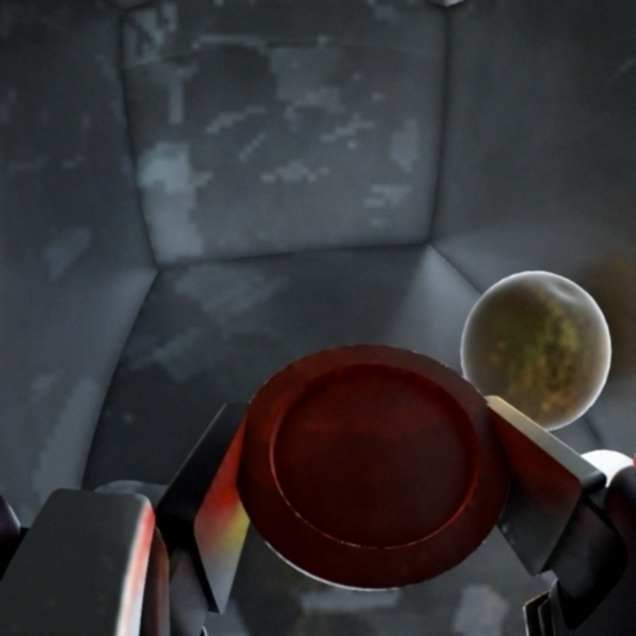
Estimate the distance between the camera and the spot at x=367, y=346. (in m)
about 0.071 metres

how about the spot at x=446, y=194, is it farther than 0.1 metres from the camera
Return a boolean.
true

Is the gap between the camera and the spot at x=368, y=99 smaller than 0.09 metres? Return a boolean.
false

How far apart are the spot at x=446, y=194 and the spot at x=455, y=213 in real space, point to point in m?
about 0.020 metres

